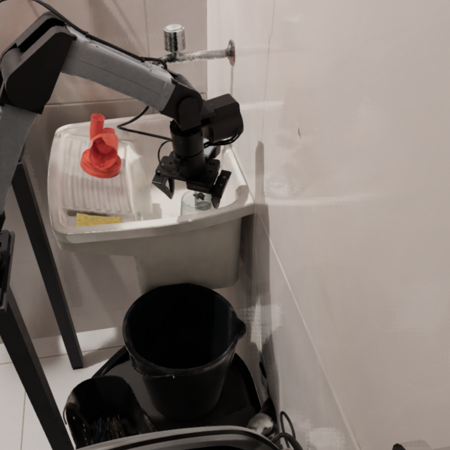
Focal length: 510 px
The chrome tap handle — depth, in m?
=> 1.014
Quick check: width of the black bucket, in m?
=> 0.257
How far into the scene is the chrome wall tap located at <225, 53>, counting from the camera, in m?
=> 1.071
